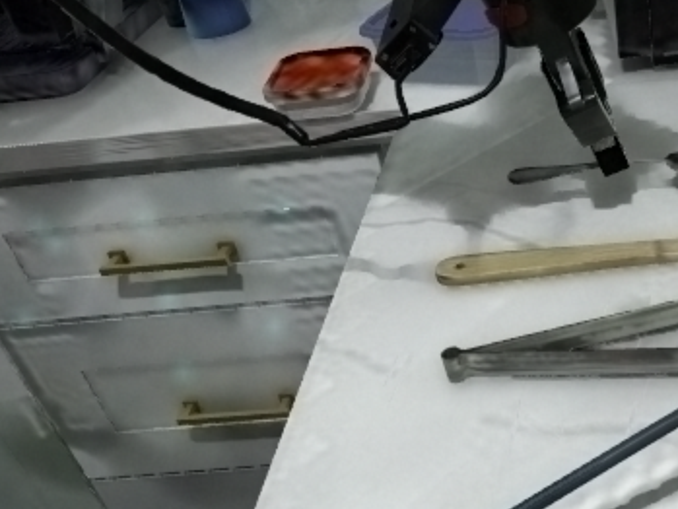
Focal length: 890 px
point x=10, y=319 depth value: 1235 mm
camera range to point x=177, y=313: 1176 mm
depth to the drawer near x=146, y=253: 1137 mm
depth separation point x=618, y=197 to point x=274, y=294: 439 mm
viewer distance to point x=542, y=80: 912 mm
